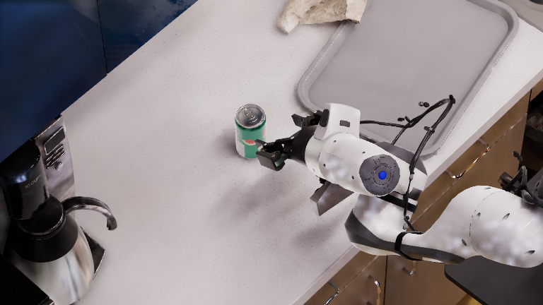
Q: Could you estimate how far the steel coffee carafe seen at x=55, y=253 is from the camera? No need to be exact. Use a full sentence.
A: The camera sees the steel coffee carafe seen at x=55, y=253 at a depth of 3.2 meters.
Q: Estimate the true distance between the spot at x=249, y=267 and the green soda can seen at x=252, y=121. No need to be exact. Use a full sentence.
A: The 3D distance between the spot at x=249, y=267 and the green soda can seen at x=252, y=121 comes to 0.3 meters.
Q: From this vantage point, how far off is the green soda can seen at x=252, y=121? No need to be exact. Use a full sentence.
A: The green soda can seen at x=252, y=121 appears at a camera distance of 3.4 meters.
